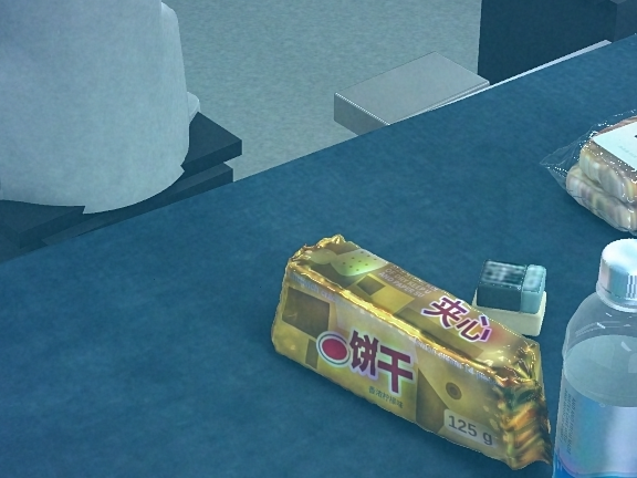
How far into the scene is the clear water bottle at (616,386), counting from the camera? Reply in plain English.
From the lens, the clear water bottle at (616,386) is about 95.3cm away.
Looking at this photo, what's the depth of the point at (364,40)? Reply in plain English.
The point at (364,40) lies at roughly 303.8cm from the camera.
How far is the point at (31,423) from me, looking through this camera? Reply in plain English.
The point at (31,423) sits 110.5cm from the camera.
distance from camera to the point at (167,363)? Reply in plain English.
The point at (167,363) has a depth from the camera of 114.9cm.
How distant is the clear water bottle at (616,386) from the point at (21,376)? Reply in plain English.
From the point at (21,376) to the clear water bottle at (616,386) it is 35.4cm.
